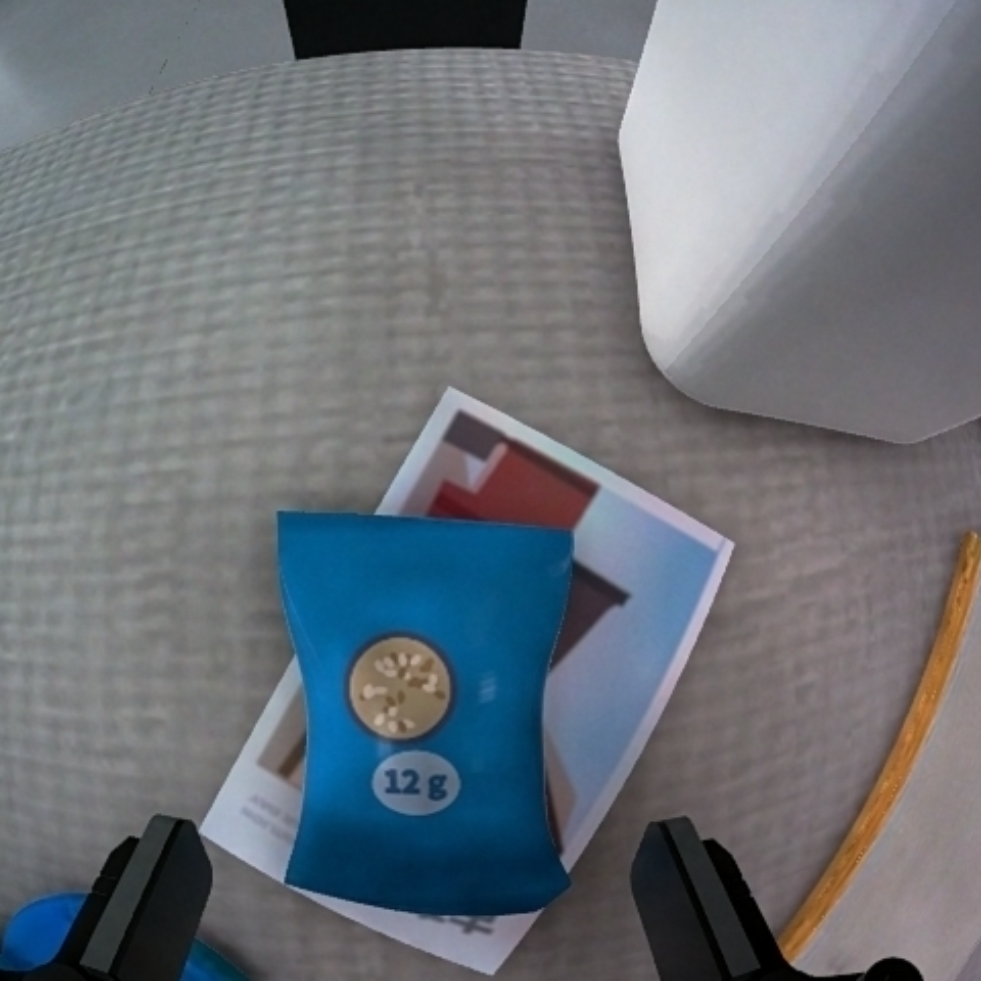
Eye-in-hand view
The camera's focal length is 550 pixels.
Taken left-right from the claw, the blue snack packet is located 0.3 cm to the left.
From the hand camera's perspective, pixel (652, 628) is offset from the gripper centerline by 1.9 cm up.
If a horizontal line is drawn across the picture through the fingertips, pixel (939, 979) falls below it.
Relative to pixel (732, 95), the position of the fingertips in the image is lower.
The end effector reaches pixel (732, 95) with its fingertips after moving 6.3 cm to the right, 14.6 cm up and 2.6 cm forward.
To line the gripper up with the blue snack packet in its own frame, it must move 0.7 cm up.
